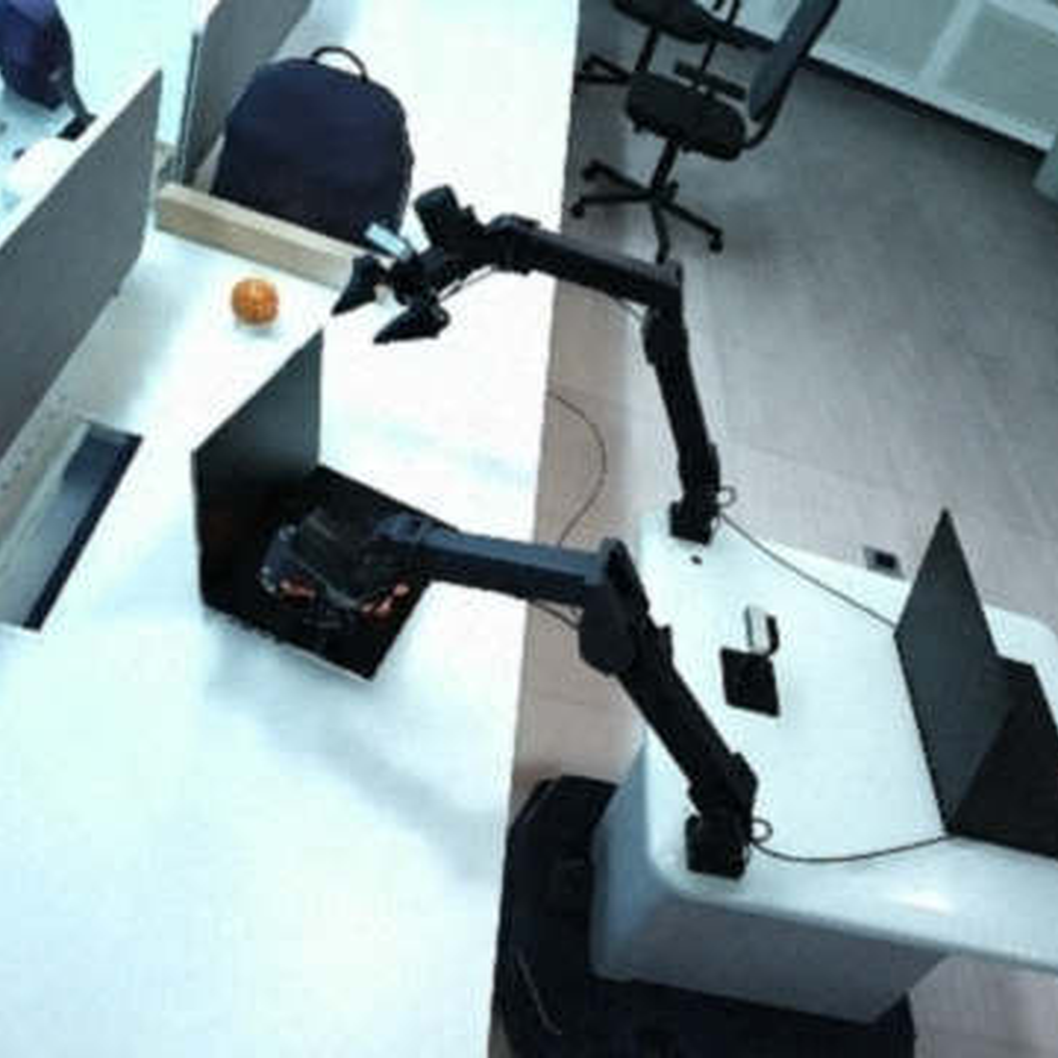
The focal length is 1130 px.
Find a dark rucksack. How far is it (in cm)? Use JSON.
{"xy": [327, 160], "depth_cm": 190.9}
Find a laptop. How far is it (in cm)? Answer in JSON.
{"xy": [968, 750], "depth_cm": 148.4}
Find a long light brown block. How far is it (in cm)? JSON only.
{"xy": [298, 248], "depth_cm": 192.2}
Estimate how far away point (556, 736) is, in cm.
240.6
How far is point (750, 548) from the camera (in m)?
1.859
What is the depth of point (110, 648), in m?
1.287
